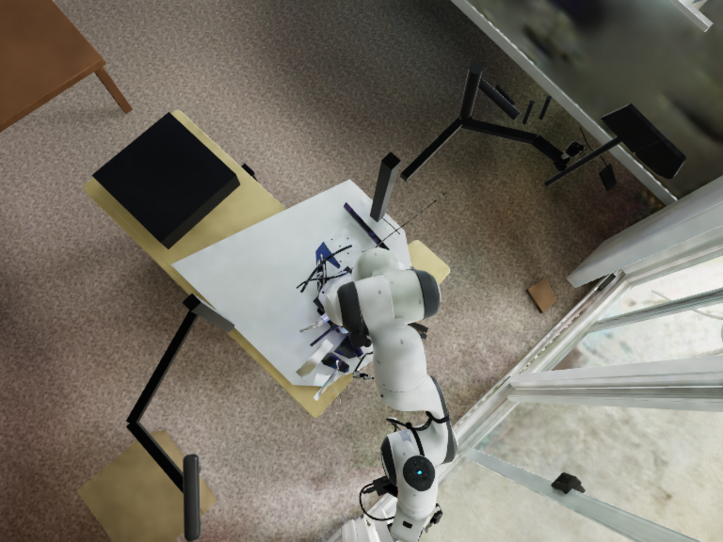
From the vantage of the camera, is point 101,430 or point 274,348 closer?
point 274,348

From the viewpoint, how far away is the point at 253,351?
167.1cm

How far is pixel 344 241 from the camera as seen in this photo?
1770 mm

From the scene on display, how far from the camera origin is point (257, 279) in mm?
1718

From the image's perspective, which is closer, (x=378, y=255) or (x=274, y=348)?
(x=378, y=255)

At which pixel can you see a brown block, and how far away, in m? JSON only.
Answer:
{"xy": [540, 289], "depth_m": 2.471}

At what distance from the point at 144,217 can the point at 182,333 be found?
1.957 ft

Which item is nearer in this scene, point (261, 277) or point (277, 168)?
point (261, 277)

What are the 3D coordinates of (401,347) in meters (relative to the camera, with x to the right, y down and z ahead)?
(0.076, 0.145, 0.929)

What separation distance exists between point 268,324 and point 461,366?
3.640 ft

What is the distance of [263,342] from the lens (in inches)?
65.64

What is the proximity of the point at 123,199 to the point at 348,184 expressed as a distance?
0.784 metres

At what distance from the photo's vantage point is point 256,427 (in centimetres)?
226.7

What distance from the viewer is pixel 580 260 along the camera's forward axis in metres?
2.558

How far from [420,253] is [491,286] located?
0.849 metres

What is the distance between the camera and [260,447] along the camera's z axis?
2.248 m

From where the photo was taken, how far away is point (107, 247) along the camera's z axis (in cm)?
242.7

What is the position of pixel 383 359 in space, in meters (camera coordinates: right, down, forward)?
(0.043, 0.171, 0.945)
